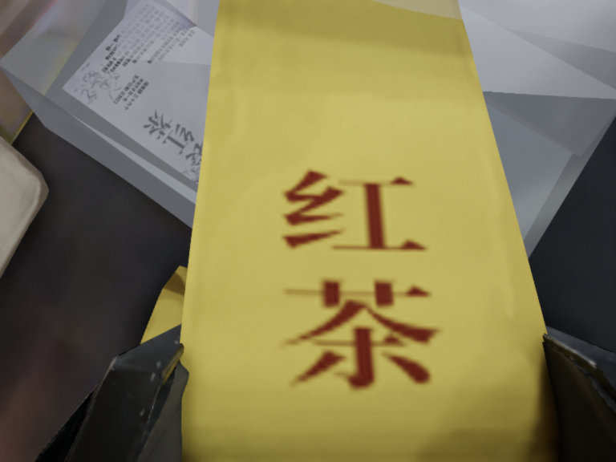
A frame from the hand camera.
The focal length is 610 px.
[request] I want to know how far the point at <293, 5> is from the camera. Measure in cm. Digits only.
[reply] 14.3
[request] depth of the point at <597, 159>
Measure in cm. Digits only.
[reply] 32.8
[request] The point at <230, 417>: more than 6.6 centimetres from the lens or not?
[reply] yes
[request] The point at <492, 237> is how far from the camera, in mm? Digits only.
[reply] 104
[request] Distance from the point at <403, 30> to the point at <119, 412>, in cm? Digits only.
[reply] 10.7
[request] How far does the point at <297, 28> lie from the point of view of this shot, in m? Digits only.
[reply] 0.137
